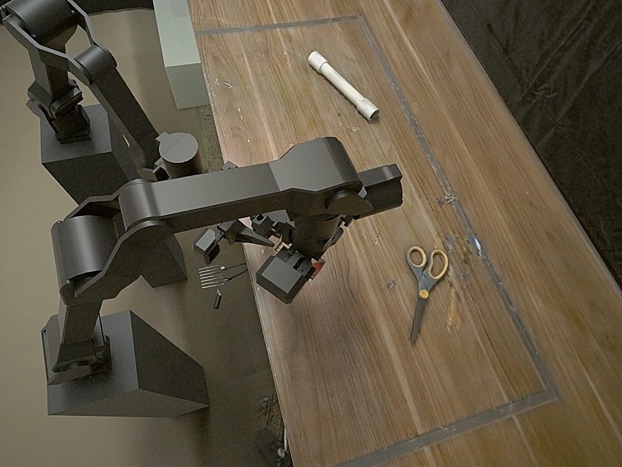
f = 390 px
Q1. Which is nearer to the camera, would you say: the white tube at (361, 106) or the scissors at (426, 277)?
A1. the scissors

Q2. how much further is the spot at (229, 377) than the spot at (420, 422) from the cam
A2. 0.81 m

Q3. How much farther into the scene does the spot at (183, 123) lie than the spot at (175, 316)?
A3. 0.41 m

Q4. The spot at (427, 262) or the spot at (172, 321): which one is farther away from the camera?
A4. the spot at (172, 321)

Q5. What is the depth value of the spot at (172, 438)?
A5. 1.39 m

